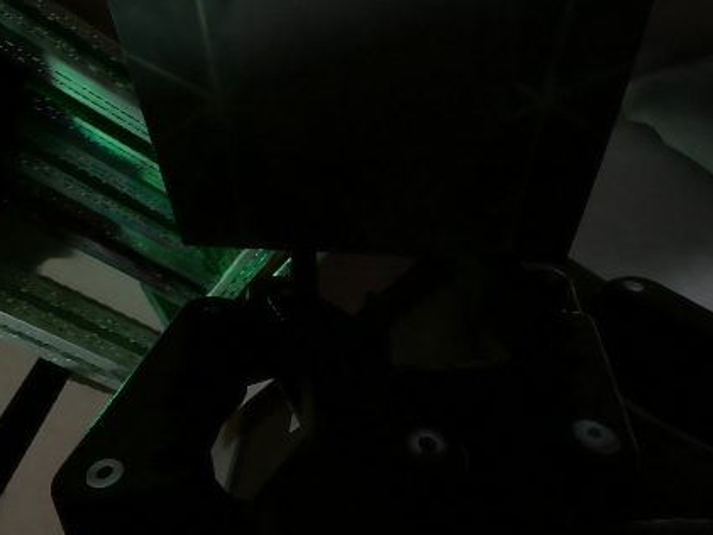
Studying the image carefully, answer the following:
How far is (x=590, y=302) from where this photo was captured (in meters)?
0.133

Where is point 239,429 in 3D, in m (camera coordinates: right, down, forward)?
(-0.347, 0.465, 1.451)

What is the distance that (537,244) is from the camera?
0.457 feet

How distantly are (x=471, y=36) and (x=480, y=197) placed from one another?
40 millimetres

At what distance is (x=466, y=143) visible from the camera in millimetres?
120

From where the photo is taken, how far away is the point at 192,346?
0.335 ft

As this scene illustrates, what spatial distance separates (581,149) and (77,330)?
36.0 cm

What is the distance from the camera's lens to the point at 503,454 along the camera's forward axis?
0.278 ft

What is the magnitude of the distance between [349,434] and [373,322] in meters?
0.243

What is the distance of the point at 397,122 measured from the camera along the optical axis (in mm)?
117

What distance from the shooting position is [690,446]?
3.48 inches

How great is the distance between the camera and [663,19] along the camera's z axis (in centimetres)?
21.8

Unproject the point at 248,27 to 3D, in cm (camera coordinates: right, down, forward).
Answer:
(-2.3, -5.1, 10.3)

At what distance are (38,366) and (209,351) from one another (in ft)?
1.342

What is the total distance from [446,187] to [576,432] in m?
0.066

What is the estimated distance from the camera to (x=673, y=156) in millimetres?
260

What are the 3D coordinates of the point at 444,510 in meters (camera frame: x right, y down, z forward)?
(0.012, 0.035, 0.075)

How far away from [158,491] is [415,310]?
0.879 meters
